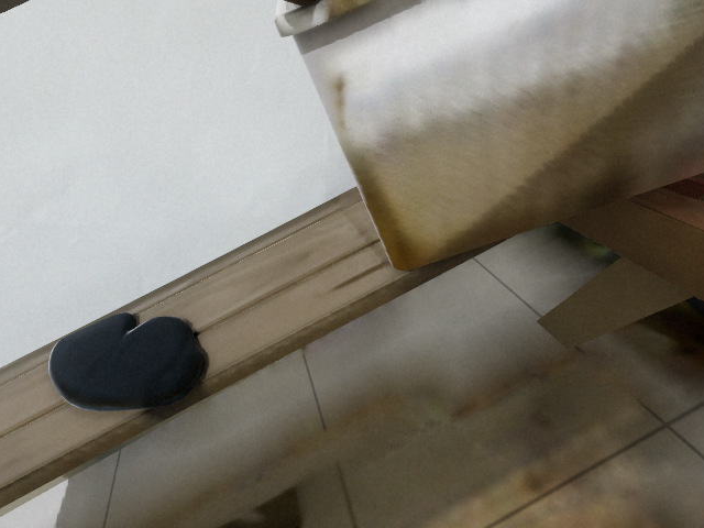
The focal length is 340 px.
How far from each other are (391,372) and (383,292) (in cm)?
46.6

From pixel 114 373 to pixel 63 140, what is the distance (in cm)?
37.1

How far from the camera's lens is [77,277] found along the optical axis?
1.938ft

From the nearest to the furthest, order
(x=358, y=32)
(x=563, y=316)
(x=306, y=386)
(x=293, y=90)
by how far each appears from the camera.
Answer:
(x=358, y=32) < (x=293, y=90) < (x=563, y=316) < (x=306, y=386)

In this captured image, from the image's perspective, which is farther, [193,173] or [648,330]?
[648,330]

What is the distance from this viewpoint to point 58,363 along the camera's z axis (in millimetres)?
382

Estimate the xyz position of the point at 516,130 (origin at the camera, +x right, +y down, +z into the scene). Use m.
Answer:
(0.113, -0.092, 0.234)

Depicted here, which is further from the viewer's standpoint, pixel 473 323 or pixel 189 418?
pixel 189 418

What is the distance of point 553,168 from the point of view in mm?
259

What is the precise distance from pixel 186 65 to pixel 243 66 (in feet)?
0.26

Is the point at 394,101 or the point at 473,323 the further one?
the point at 473,323

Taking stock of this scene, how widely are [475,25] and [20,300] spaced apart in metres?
0.77

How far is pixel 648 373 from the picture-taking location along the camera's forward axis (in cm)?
57.2

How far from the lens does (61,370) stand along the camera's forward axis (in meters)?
0.37

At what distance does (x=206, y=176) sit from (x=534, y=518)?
0.73m

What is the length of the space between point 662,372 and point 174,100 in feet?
2.93

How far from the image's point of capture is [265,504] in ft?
2.06

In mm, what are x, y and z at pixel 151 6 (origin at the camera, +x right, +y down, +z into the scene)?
(-265, -340, 445)

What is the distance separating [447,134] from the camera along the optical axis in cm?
23.0

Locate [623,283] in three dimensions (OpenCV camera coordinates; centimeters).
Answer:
(34.9, 2.5, 43.8)

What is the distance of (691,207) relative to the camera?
0.998ft

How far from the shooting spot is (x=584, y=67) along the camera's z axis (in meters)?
0.21

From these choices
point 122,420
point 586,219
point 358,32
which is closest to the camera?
point 358,32
